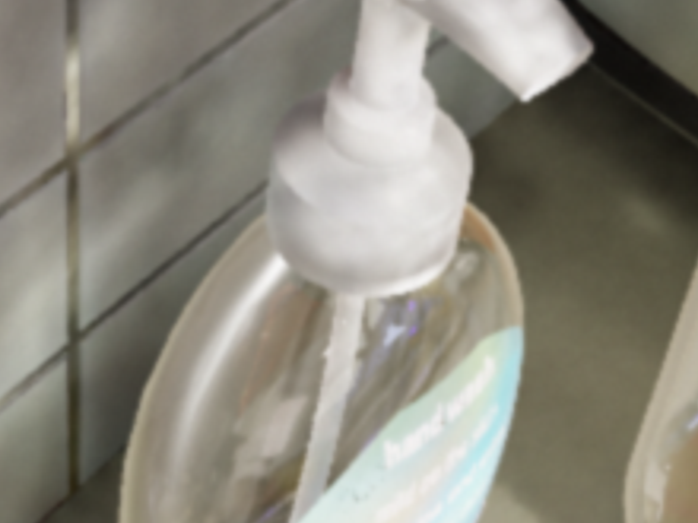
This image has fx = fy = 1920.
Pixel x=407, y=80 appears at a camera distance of 258 millimetres.
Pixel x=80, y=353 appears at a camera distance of 358 millimetres.
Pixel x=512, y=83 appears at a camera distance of 233 millimetres.
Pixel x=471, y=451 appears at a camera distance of 311 millimetres.
